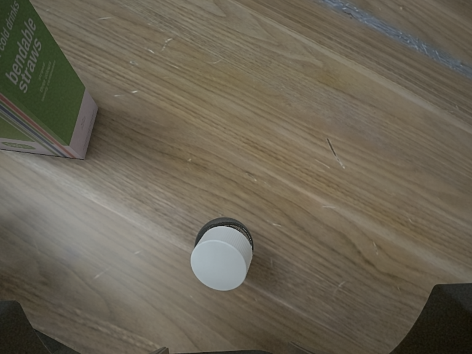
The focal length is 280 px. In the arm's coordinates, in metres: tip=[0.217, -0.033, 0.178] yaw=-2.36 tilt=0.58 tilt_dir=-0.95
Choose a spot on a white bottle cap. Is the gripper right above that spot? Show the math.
White bottle cap: pixel (219, 253)
Going straight down, the gripper lands at: (212, 307)
Offset right in the picture ≈ -0.002 m
Offset up in the picture ≈ 0.047 m
Picture right, in the arm's axes = (cos(yaw), sin(yaw)) = (cos(-2.36), sin(-2.36)) = (-0.710, -0.704)
Picture up, in the arm's axes = (-sin(yaw), cos(yaw)) = (0.704, -0.710)
Move = offset right × picture right + offset up × picture up = -0.002 × (-0.710, -0.704) + 0.047 × (0.704, -0.710) = (0.035, -0.032) m
Goal = tip + move = (0.217, -0.033) + (0.035, -0.032) = (0.252, -0.065) m
Distance to move = √(0.035² + (-0.032)²) = 0.047 m
Lined up (within 0.02 m)? 0.047 ≥ 0.02, so no
